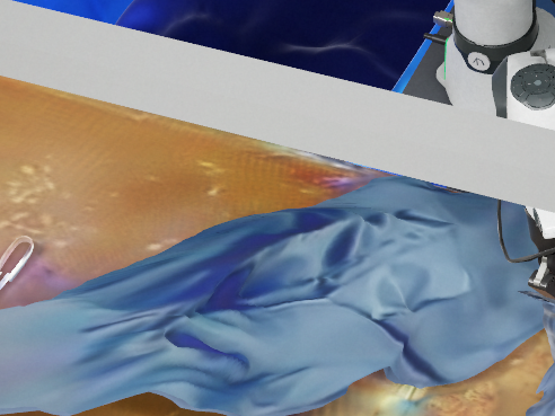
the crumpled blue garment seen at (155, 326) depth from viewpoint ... 4.44 m
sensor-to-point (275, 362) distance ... 4.44 m
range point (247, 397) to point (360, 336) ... 0.18 m
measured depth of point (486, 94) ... 4.75 m
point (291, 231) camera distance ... 4.56 m
